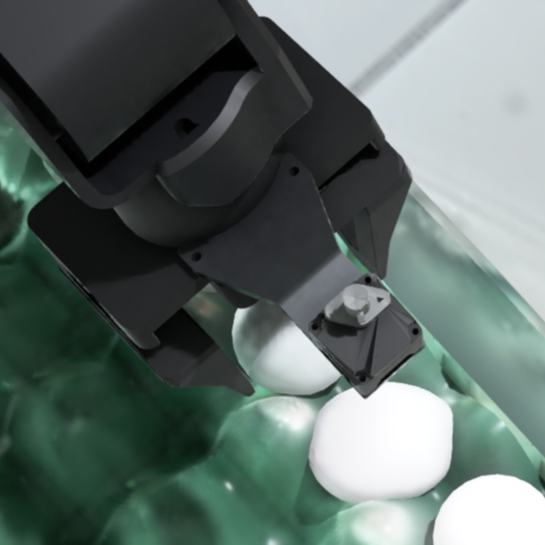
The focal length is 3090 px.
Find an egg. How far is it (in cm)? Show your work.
Position in the image: (414, 454)
Edges: (309, 448), (452, 435)
Apparent span = sqrt((452 - 309)**2 + (448 - 435)**2) = 144 px
Physical span ~ 4.9 cm
Distance = focal length * physical span / apparent span = 3090 * 4.9 / 144 = 105.1 cm
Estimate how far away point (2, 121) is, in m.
1.065
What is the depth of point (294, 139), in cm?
96.3
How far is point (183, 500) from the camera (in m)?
1.044
